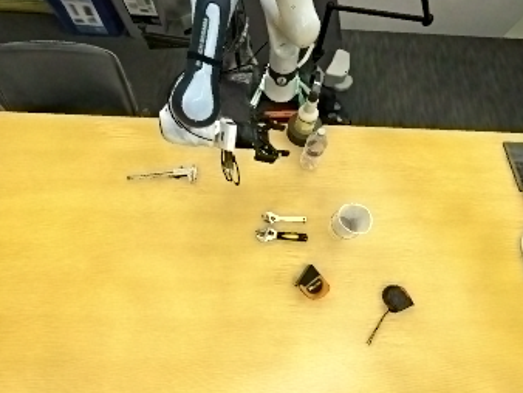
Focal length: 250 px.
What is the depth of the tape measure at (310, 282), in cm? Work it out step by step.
Physical size ≈ 8.5 cm
Opposite edges: (301, 273), (323, 295)
Size in the image = √((323 - 301)² + (295 - 273)²) = 31 px
Distance = focal length × physical size / size in the image = 250 × 8.5 / 31 = 68.5 cm
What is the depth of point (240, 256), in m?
0.785
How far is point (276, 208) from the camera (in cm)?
84.6
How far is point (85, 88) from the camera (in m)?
0.925
